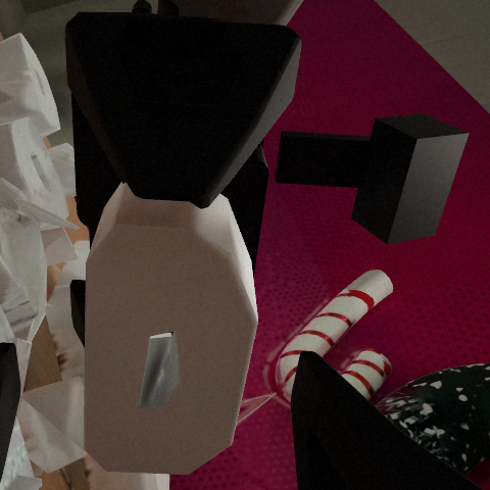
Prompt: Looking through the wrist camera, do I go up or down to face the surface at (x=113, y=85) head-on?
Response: Up.

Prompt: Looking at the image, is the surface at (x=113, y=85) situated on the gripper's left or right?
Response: Left.

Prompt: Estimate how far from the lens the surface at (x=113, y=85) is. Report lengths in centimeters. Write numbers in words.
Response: Fourteen centimetres.

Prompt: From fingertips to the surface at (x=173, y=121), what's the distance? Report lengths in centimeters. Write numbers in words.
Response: Eleven centimetres.

